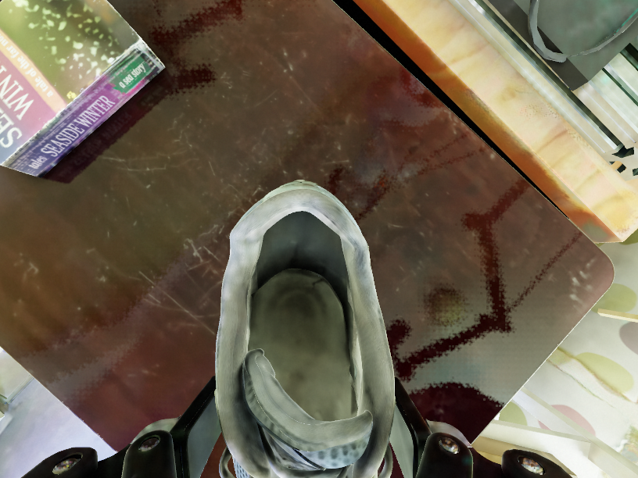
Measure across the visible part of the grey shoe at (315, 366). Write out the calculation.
Actual size ≈ 7.1 cm
Edges: (215, 380), (391, 357)
Size in pixels = sqrt((391 - 215)^2 + (380 - 357)^2) = 177 px
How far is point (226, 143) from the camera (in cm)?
24.3
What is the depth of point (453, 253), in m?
0.245
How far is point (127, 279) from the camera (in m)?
0.240
